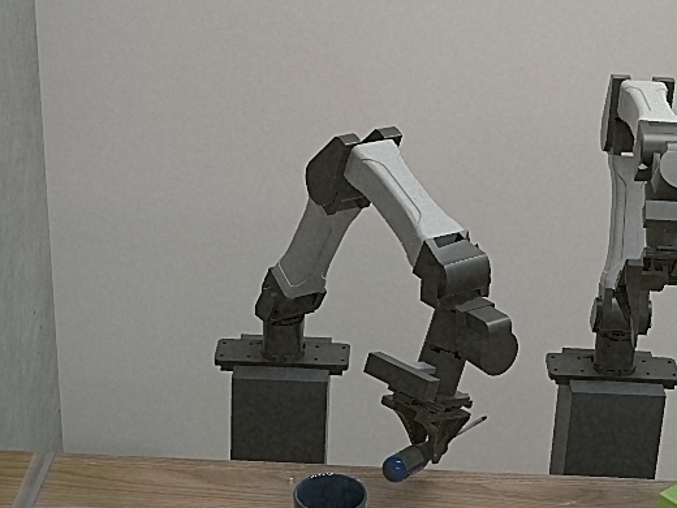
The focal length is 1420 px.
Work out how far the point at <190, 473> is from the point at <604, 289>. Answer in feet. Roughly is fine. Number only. 2
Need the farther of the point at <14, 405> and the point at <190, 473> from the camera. point at <14, 405>
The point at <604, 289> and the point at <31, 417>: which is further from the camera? point at <31, 417>
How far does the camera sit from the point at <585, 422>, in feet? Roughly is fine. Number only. 7
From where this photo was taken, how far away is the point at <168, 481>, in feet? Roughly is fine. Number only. 6
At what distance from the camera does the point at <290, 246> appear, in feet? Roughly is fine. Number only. 7
